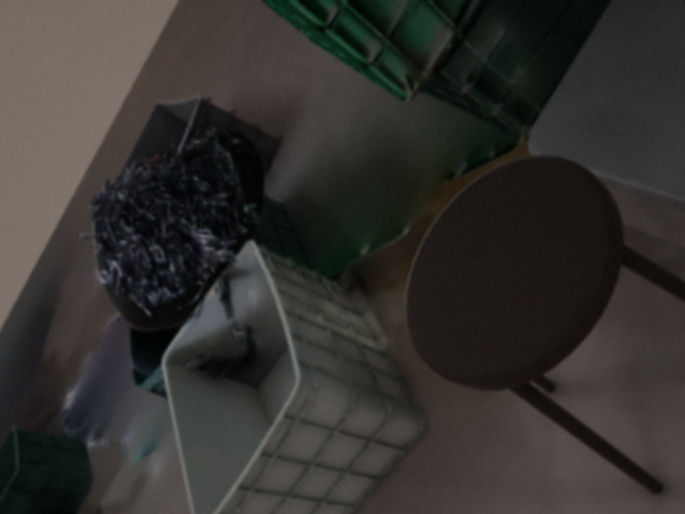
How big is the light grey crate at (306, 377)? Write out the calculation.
True size ≈ 61.3 cm
Opposite edges: (188, 505), (358, 309)
Apparent size = √((358 − 188)² + (505 − 309)²) = 259 px
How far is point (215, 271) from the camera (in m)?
1.648
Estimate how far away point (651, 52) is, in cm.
94.3
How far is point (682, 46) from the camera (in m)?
0.906
